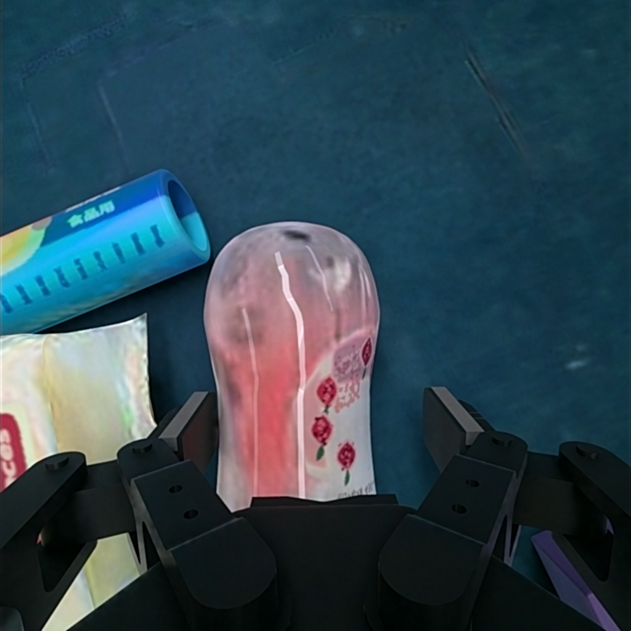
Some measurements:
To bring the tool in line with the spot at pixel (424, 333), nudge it right.
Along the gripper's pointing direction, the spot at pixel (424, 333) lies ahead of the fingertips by 3.9 cm.
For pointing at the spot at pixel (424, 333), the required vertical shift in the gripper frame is up.
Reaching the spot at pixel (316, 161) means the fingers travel 0.1 cm left, 10.3 cm up and 7.2 cm forward.
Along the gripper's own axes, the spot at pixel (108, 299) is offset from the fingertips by 9.8 cm left, 3.7 cm up and 4.0 cm forward.
